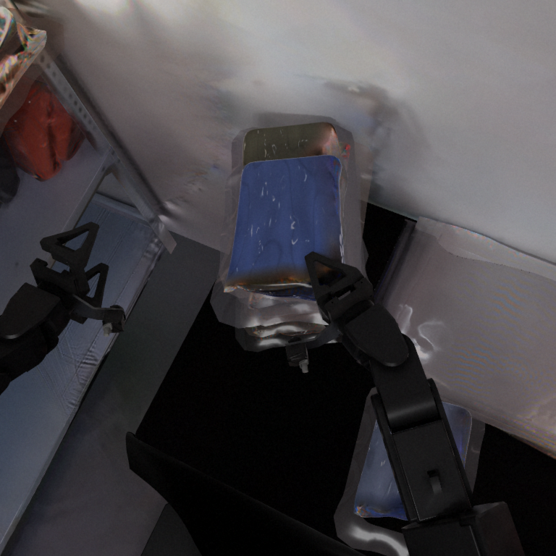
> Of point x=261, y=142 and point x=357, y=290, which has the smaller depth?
point x=357, y=290
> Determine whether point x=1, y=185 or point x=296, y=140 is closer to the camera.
point x=296, y=140
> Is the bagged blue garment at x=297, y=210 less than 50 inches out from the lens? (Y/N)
Y
